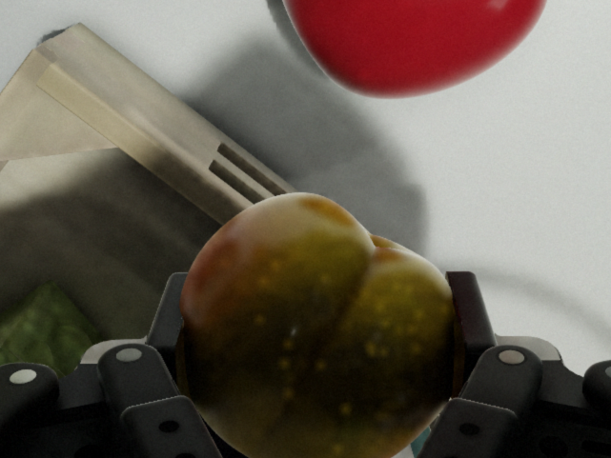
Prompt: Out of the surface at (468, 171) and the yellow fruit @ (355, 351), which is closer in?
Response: the yellow fruit @ (355, 351)

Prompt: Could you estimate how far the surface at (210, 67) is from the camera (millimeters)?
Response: 320 mm

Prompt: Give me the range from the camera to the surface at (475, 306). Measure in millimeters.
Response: 196 mm

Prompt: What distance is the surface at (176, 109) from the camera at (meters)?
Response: 0.311 m

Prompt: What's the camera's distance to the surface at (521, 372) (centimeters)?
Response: 16.8 cm

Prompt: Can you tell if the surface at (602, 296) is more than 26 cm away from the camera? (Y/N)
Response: Y

